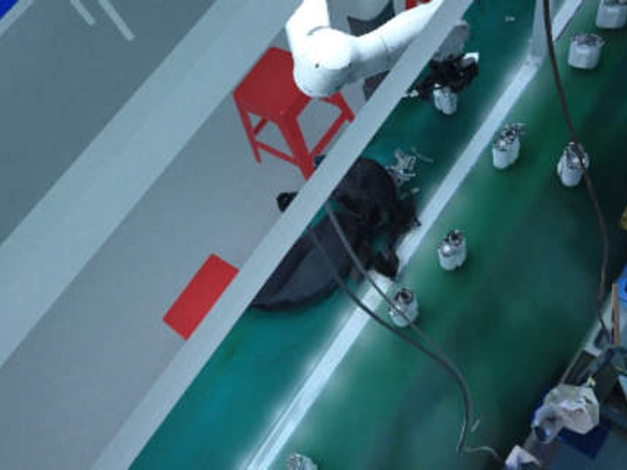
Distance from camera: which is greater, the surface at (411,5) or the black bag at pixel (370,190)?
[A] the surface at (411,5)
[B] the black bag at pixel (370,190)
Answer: A
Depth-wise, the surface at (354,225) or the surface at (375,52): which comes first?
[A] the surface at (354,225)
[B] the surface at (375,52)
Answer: B
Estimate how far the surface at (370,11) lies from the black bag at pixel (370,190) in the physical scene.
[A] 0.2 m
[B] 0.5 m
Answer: B
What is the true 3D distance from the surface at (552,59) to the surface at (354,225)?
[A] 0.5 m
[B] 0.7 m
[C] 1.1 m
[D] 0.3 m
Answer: B
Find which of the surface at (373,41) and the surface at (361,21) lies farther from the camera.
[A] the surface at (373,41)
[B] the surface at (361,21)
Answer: B
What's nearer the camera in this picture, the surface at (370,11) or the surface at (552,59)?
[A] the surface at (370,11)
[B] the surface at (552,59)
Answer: B
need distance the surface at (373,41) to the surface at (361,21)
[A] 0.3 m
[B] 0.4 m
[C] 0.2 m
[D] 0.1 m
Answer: B
